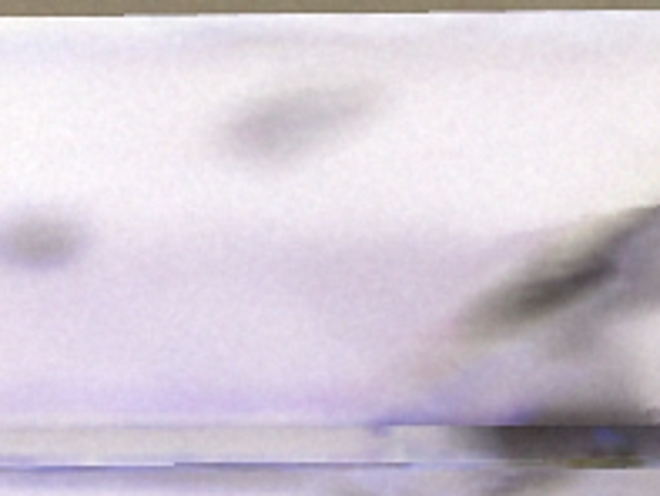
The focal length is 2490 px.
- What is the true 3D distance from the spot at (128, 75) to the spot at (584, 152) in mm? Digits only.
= 19
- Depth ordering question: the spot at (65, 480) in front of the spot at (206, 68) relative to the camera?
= no
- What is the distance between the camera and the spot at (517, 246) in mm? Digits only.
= 108
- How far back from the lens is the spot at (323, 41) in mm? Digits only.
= 98
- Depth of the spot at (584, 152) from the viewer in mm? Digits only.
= 103
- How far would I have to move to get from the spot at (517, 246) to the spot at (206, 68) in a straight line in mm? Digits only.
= 17
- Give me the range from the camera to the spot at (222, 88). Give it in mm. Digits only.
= 100
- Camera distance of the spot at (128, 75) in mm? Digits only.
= 99
